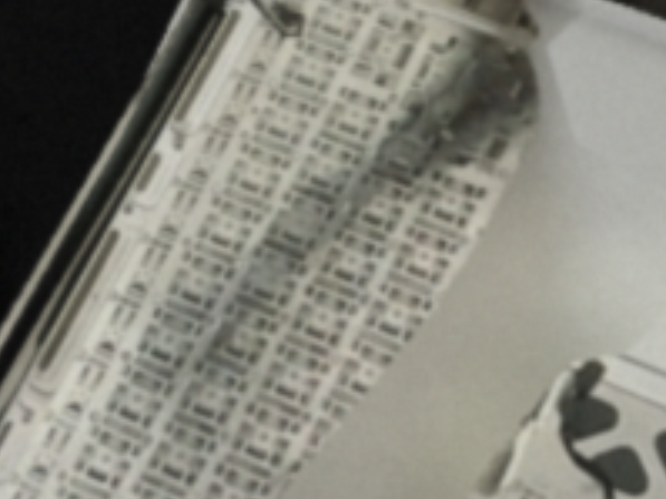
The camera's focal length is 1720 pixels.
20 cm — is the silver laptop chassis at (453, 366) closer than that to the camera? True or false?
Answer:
false
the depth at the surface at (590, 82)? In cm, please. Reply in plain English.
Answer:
The range from the camera to the surface at (590, 82) is 52.0 cm.
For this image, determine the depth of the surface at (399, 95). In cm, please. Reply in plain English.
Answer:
From the viewpoint of this photo, the surface at (399, 95) is 52.3 cm away.
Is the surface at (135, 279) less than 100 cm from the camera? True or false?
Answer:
true
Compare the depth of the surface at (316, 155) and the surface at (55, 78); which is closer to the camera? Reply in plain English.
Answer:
Of the surface at (316, 155) and the surface at (55, 78), nearest the camera position is the surface at (316, 155).
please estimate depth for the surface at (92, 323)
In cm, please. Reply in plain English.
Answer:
The depth of the surface at (92, 323) is 50.3 cm.
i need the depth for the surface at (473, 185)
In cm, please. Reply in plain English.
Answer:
Measured from the camera, the surface at (473, 185) is 51.0 cm away.
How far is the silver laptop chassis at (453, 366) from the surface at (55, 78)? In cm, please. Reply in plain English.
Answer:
The distance separating the silver laptop chassis at (453, 366) and the surface at (55, 78) is roughly 69.1 cm.
